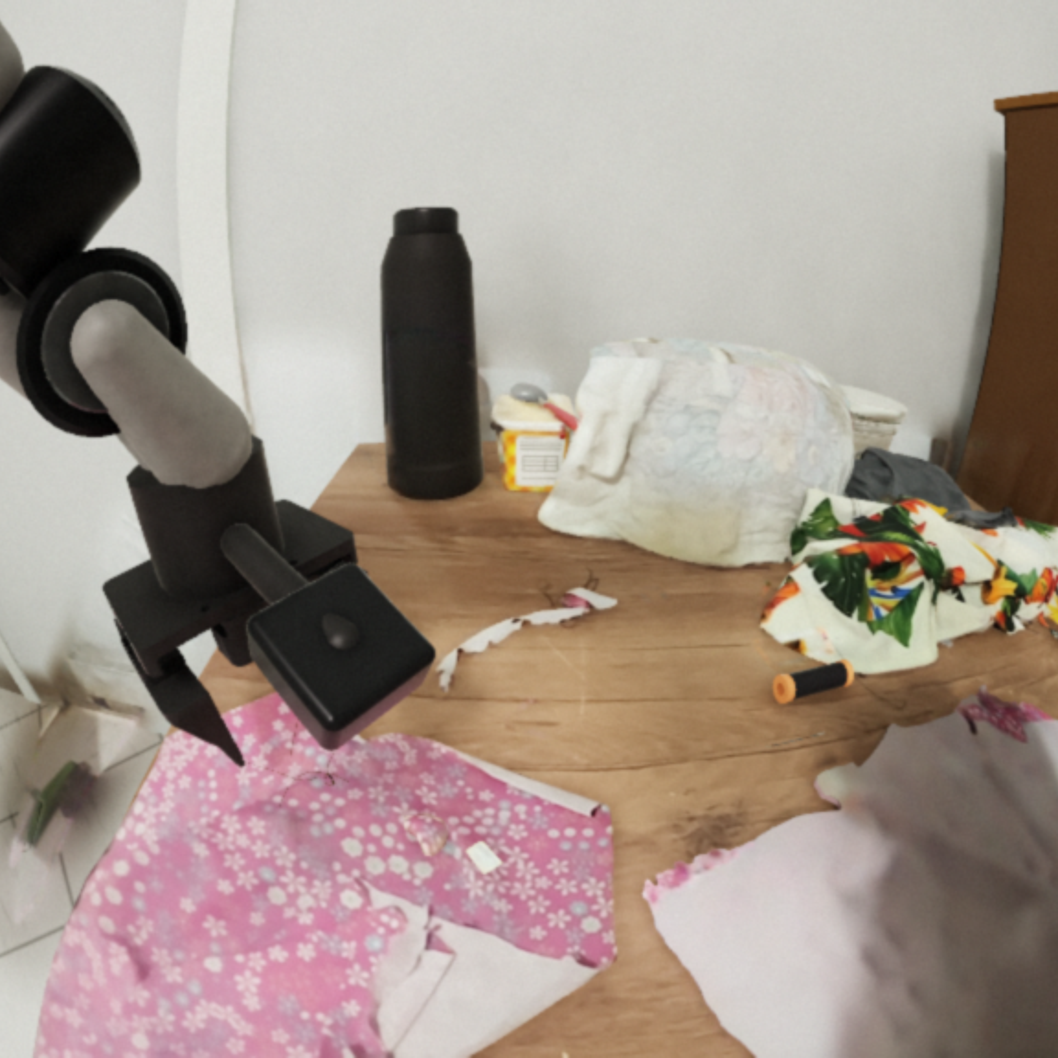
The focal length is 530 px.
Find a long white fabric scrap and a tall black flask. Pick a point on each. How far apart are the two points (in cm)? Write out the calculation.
Long white fabric scrap: at (574, 596), depth ≈ 39.4 cm
Tall black flask: at (421, 359), depth ≈ 47.9 cm
Gap across the image ≈ 25.2 cm
Depth gap = 47.9 − 39.4 = 8.5 cm
Distance = √(gap across the image² + depth gap²) = √(25.2² + 8.5²) = 26.6 cm
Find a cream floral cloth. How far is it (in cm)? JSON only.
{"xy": [893, 557], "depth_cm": 34.8}
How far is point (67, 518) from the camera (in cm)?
78.8
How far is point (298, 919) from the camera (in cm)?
17.4
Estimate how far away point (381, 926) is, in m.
0.178
